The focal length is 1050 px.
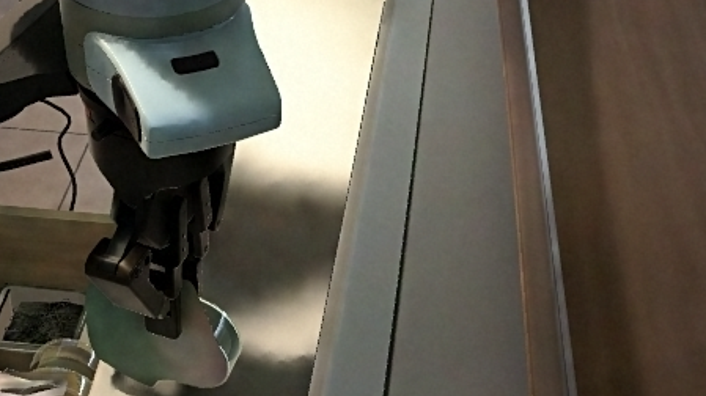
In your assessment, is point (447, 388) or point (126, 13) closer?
point (447, 388)

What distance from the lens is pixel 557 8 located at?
0.446 metres

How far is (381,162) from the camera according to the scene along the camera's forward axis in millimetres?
364

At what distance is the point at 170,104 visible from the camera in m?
0.449

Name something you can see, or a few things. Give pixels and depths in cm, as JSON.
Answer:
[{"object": "green tape dispenser", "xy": [192, 357], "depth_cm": 63.9}]

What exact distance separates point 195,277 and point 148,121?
202 mm

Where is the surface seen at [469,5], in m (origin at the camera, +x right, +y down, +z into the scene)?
(0.050, -0.084, 0.455)

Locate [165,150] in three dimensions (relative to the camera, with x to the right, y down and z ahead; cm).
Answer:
(-8.0, -2.1, 45.1)

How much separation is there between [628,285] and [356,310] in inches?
3.23

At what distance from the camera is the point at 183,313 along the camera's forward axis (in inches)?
24.26

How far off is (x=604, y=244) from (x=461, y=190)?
2.01 inches

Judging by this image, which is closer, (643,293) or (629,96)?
(643,293)

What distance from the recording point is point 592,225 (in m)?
0.338

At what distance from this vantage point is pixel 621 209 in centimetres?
34.5

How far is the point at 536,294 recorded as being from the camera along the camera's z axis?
10.29 inches

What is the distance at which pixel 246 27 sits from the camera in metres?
0.483

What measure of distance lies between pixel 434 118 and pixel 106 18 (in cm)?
16.6

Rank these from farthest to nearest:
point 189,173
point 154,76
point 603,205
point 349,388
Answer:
point 189,173, point 154,76, point 603,205, point 349,388
